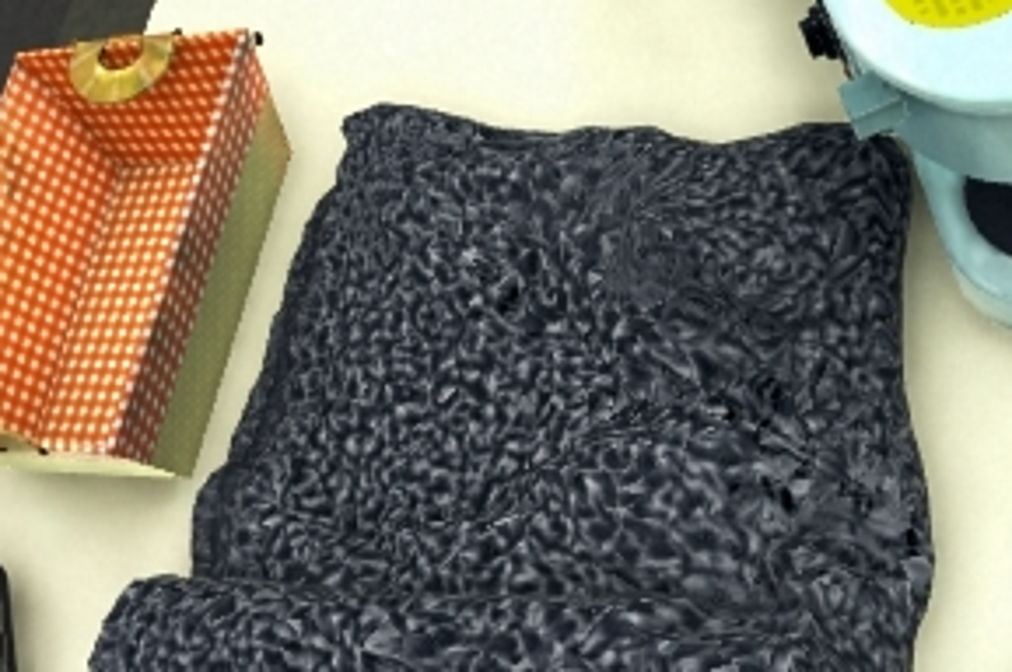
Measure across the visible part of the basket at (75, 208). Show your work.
Actual size ≈ 27.1 cm
Edge pixels: (30, 468), (165, 32)
Size in the image = √((165 − 30)² + (468 − 32)²) = 456 px
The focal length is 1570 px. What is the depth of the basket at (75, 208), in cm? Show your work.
Distance = focal length × actual size / size in the image = 1570 × 27.1 / 456 = 93.3 cm
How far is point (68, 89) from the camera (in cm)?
100.9
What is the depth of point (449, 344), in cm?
83.0
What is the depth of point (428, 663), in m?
0.699
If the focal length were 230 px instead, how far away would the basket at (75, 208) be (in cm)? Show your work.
Distance = focal length × actual size / size in the image = 230 × 27.1 / 456 = 13.7 cm
